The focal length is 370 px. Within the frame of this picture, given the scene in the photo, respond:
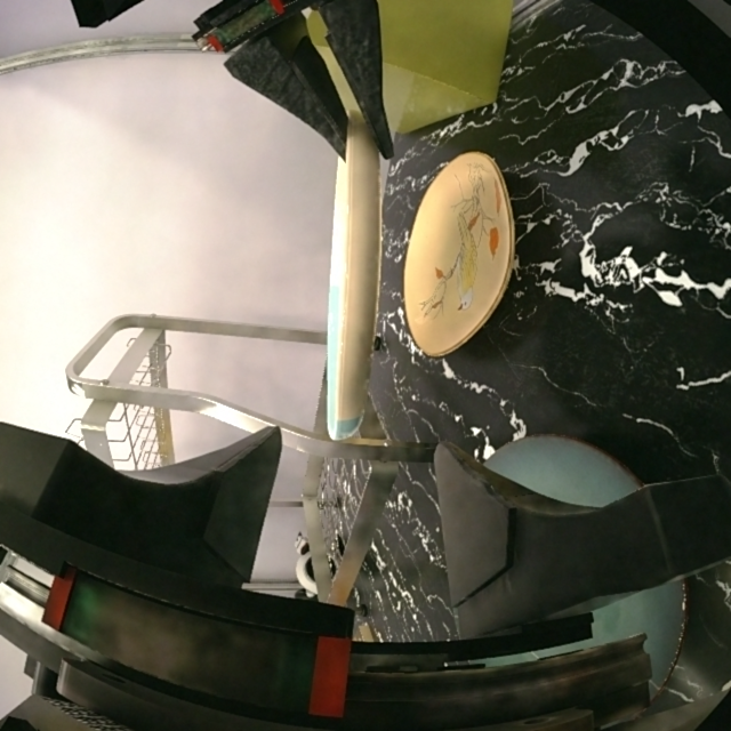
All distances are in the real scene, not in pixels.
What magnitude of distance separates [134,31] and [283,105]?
686 millimetres

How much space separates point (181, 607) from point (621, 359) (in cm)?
22.7

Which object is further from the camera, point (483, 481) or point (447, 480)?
point (447, 480)

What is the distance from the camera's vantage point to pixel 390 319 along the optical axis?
0.552 metres

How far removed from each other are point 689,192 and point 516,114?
0.201m

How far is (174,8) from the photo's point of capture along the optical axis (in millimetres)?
336

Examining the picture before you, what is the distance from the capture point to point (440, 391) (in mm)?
389

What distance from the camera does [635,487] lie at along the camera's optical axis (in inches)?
5.33

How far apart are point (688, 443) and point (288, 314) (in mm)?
643

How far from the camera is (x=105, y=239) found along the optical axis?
1.765ft

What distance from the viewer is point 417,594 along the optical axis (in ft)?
1.245

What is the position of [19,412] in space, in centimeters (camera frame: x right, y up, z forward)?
(-77.7, -10.7, 56.7)

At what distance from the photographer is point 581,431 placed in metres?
0.204

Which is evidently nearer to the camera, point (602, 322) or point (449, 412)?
point (602, 322)

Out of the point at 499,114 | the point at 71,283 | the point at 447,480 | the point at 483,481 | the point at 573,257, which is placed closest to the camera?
the point at 483,481

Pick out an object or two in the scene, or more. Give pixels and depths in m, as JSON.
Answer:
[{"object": "cream plate", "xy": [470, 205], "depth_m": 0.331}, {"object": "silver dish rack", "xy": [160, 398], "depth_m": 0.328}]

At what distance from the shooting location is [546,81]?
0.732ft

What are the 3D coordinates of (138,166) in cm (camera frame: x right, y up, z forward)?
(-41.3, 36.3, 51.5)
